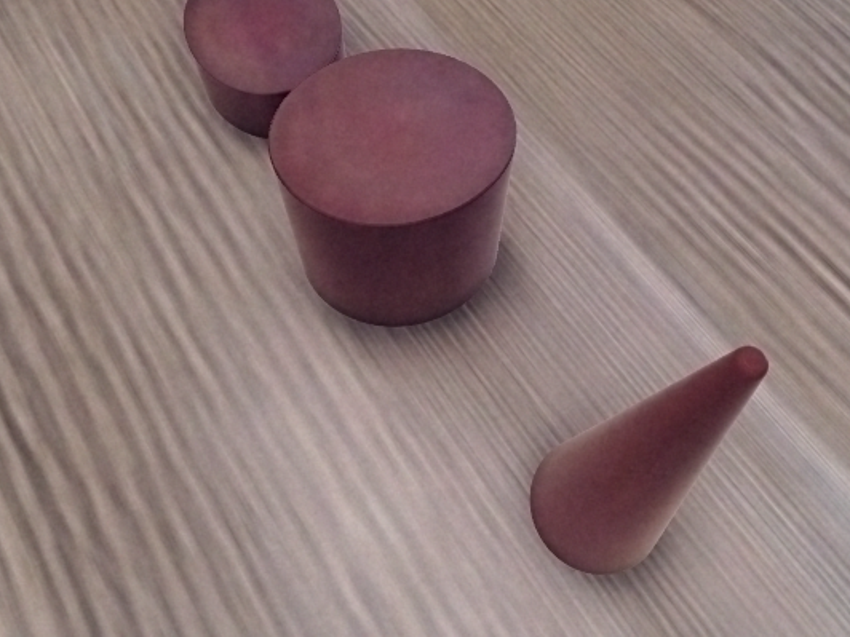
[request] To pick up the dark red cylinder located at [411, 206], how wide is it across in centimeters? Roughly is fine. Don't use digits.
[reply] Four centimetres.
